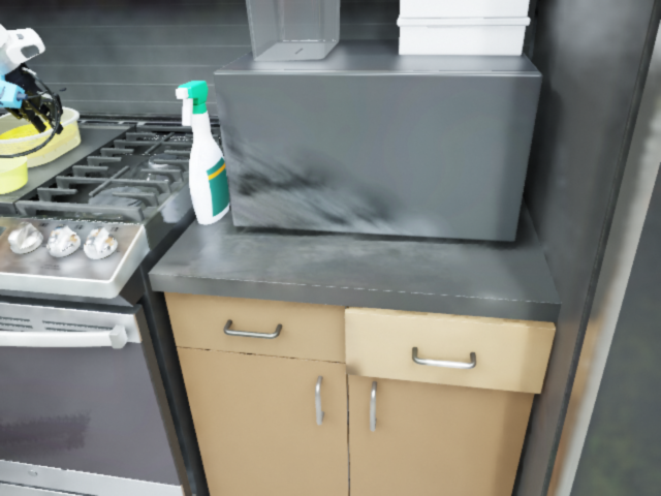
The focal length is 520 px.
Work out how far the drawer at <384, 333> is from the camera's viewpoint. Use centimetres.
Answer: 89.3
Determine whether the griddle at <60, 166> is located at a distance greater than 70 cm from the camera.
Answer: Yes
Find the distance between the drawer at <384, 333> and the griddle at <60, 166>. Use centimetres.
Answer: 79.1
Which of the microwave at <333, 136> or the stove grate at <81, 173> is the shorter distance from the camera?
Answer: microwave
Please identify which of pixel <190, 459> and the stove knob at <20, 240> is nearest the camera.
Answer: stove knob at <20, 240>
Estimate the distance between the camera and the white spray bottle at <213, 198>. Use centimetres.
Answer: 106.6
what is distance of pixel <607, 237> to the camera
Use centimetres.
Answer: 63.8
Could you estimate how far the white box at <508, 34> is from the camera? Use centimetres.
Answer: 92.8
